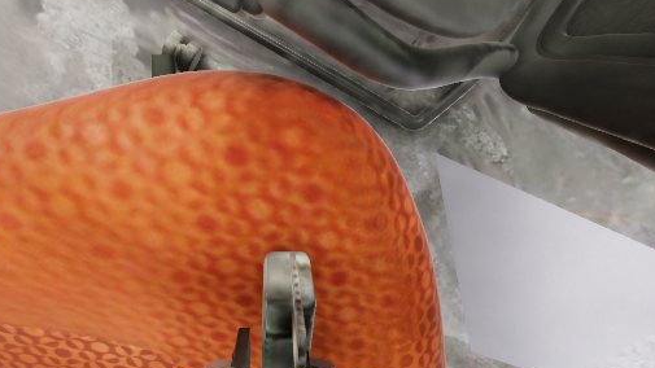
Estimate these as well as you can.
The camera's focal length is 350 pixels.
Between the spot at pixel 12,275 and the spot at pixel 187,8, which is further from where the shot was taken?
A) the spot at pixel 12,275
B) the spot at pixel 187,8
B
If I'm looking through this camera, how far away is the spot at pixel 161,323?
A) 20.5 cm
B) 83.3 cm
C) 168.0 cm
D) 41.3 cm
A
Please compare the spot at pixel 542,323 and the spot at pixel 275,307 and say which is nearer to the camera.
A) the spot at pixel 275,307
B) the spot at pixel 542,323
A
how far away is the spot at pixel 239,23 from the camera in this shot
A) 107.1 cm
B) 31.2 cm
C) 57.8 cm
C
